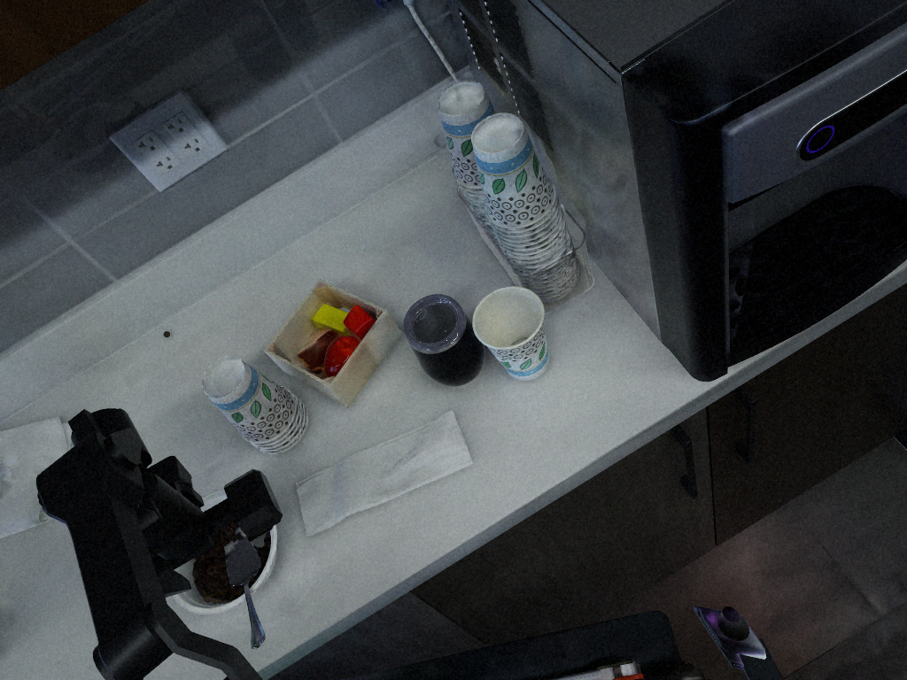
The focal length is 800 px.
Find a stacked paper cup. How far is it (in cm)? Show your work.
Position in the image: (533, 194)
Opposite edges: (480, 121), (532, 224)
Span in pixels = sqrt((532 - 480)^2 + (224 - 121)^2) = 115 px
Real span ≈ 13.4 cm
Distance from the camera = focal length * real span / span in pixels = 800 * 13.4 / 115 = 93.2 cm
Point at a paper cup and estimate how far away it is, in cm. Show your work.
Position in the image: (267, 407)
Opposite edges: (214, 361), (284, 432)
Span in pixels = sqrt((284 - 214)^2 + (432 - 361)^2) = 100 px
Real span ≈ 13.3 cm
Distance from the camera = focal length * real span / span in pixels = 800 * 13.3 / 100 = 106.4 cm
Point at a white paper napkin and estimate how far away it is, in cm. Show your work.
Position in the image: (393, 475)
Opposite edges: (300, 508), (464, 437)
Span in pixels = sqrt((464 - 300)^2 + (508 - 437)^2) = 179 px
Real span ≈ 23.1 cm
Distance from the camera = focal length * real span / span in pixels = 800 * 23.1 / 179 = 103.2 cm
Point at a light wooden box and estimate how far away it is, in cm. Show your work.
Position in the image: (299, 335)
Opposite edges: (303, 383), (363, 299)
Span in pixels = sqrt((363 - 303)^2 + (383 - 299)^2) = 103 px
Real span ≈ 14.4 cm
Distance from the camera = focal length * real span / span in pixels = 800 * 14.4 / 103 = 111.8 cm
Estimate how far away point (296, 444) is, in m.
1.09
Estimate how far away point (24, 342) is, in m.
1.20
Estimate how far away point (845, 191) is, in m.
0.99
